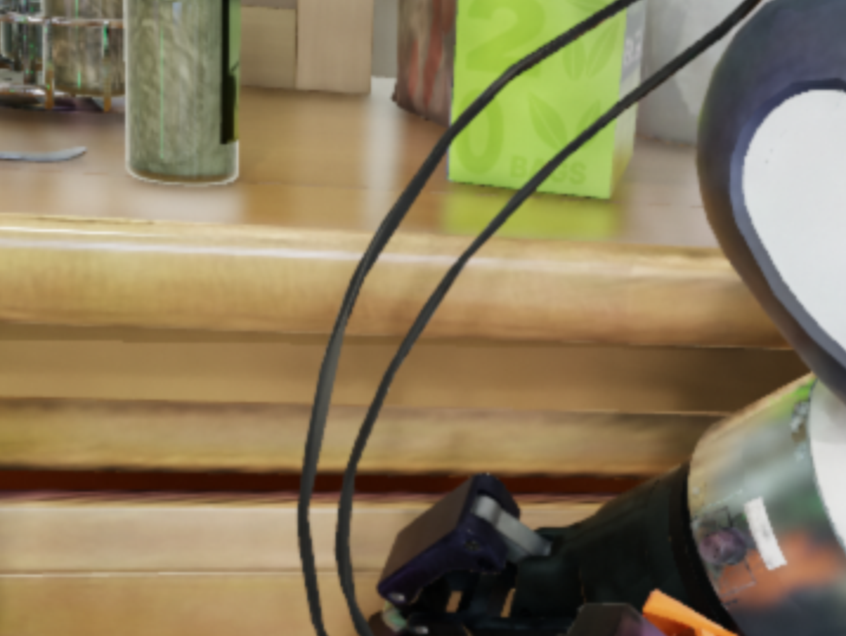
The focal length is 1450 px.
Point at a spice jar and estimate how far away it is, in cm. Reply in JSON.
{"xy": [199, 39], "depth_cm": 53.2}
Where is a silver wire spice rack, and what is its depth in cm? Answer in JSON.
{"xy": [22, 93], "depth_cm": 65.6}
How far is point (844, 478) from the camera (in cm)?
40.0
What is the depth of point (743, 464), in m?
0.427
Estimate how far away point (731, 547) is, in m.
0.419
